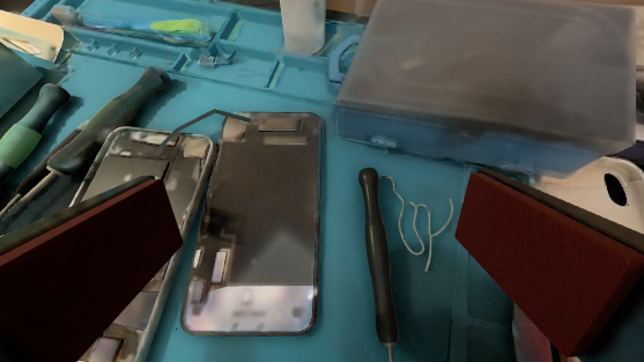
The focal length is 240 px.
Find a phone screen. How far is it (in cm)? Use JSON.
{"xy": [273, 242], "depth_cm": 14.8}
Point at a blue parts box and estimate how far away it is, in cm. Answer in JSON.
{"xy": [451, 139], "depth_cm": 15.5}
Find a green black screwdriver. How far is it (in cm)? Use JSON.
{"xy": [22, 133], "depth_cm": 16.5}
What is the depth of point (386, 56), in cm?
15.6
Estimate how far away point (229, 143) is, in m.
0.173
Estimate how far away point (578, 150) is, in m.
0.146
